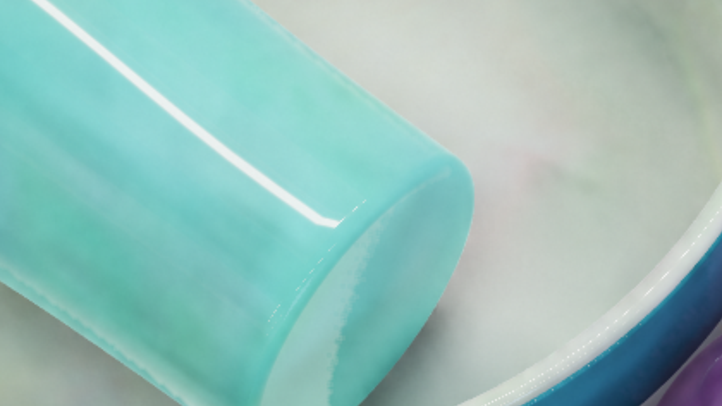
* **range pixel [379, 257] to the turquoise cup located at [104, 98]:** 35 millimeters.
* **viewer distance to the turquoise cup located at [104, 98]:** 431 millimeters.
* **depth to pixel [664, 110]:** 472 millimeters.
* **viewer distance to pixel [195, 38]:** 436 millimeters.
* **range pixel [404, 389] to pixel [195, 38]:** 52 millimeters.
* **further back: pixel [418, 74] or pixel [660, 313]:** Pixel [418, 74].
